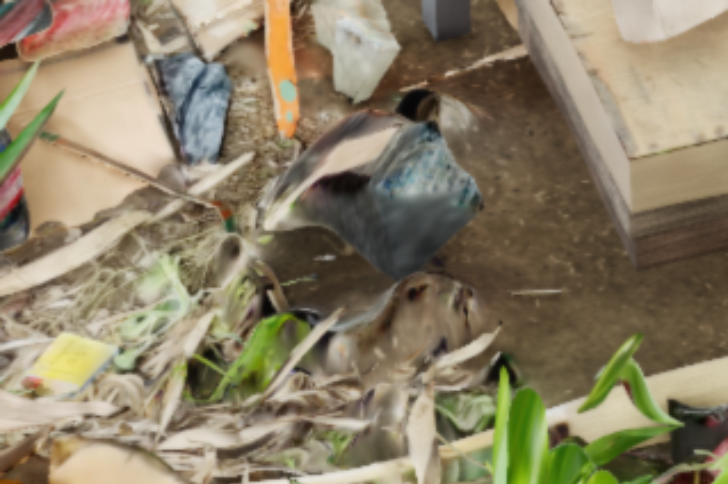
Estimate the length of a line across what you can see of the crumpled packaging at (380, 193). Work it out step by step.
Physical span ≈ 14.3 cm
Edges: (358, 250), (409, 121)
Apparent span = √((409 − 358)² + (250 − 121)²) = 139 px
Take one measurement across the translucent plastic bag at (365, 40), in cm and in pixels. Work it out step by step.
Physical span ≈ 6.5 cm
Edges: (333, 53), (389, 32)
Apparent span = √((389 − 333)² + (53 − 32)²) = 60 px
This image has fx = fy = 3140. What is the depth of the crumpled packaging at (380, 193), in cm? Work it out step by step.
Distance from the camera = focal length × physical span ÷ apparent span = 3140 × 14.3 ÷ 139 = 323.0 cm
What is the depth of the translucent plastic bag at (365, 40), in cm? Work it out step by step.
Distance from the camera = focal length × physical span ÷ apparent span = 3140 × 6.5 ÷ 60 = 340.2 cm
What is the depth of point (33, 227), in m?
3.343
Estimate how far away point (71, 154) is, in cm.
340.8
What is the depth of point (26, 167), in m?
3.397
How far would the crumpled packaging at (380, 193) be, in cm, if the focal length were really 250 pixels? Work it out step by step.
Distance from the camera = focal length × physical span ÷ apparent span = 250 × 14.3 ÷ 139 = 25.7 cm
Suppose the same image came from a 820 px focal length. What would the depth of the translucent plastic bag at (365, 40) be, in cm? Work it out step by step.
Distance from the camera = focal length × physical span ÷ apparent span = 820 × 6.5 ÷ 60 = 88.8 cm
